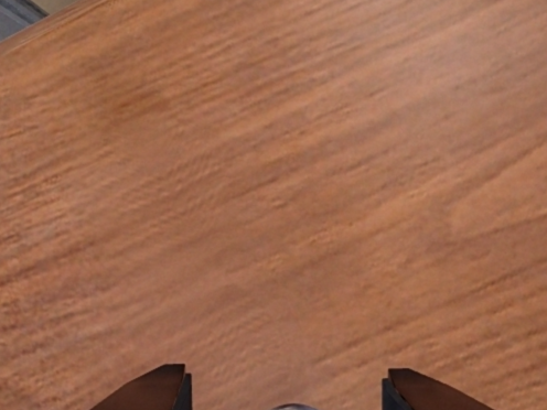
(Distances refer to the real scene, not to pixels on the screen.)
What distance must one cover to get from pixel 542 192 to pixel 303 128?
76 millimetres

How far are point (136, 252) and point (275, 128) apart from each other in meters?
0.057

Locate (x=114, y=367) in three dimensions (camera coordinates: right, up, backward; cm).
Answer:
(-4.9, -5.0, -17.6)

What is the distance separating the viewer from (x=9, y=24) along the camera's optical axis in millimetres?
766

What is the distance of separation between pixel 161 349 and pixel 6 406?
51 millimetres

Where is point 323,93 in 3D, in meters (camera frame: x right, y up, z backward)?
(0.015, 0.034, -0.173)

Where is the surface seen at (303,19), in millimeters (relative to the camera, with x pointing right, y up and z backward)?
(9, 57, -172)

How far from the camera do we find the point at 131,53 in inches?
6.75

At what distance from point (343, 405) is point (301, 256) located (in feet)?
0.157

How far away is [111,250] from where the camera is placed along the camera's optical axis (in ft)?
0.571

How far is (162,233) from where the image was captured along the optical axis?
17.4cm

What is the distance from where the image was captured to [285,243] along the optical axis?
0.175 m

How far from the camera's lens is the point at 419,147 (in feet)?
0.570

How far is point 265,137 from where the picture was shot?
17.3 cm

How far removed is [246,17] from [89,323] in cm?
10.6

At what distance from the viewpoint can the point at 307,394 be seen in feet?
0.579

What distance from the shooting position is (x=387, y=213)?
0.174m
